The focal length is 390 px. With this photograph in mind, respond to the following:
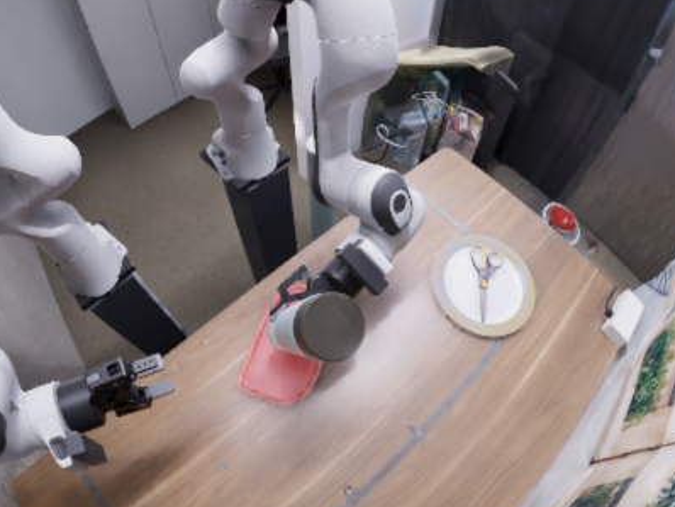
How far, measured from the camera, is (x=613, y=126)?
5.175 feet

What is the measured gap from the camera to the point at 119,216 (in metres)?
2.021

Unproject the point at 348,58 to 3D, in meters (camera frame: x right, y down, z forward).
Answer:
(0.016, -0.254, 0.461)

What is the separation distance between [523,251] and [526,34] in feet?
4.740

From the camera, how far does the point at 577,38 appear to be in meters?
1.426

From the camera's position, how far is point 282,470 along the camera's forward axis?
633 millimetres

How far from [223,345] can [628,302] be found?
0.984 meters

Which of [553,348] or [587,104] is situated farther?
[587,104]

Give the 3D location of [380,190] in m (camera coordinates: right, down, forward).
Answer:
(0.066, -0.096, 0.583)

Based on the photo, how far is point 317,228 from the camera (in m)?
1.732

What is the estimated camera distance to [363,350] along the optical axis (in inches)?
30.19

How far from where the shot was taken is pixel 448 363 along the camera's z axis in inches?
29.70

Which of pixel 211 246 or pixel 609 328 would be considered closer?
pixel 609 328

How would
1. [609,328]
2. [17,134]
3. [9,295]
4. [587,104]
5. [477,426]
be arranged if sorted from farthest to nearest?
[587,104] → [9,295] → [609,328] → [477,426] → [17,134]

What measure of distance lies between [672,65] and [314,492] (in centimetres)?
210.8

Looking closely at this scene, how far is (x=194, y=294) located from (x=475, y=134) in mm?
1600

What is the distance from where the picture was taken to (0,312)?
1024mm
